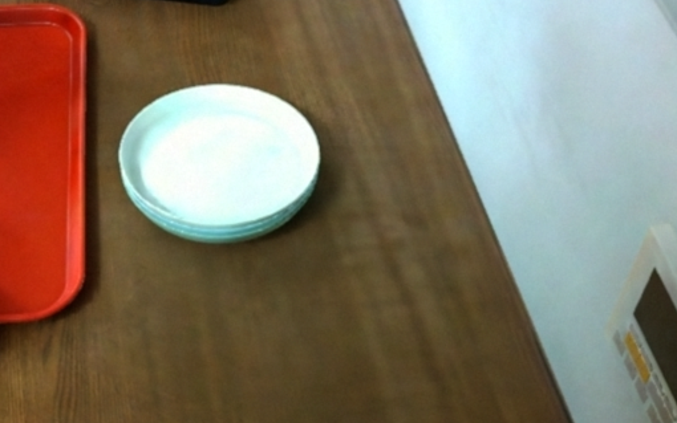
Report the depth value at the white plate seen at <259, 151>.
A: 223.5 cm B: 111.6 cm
B

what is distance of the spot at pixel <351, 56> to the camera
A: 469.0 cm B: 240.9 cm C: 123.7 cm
C

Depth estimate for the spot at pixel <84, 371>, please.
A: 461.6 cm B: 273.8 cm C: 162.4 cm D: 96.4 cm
D

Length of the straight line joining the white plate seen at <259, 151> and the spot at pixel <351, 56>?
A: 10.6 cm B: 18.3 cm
B

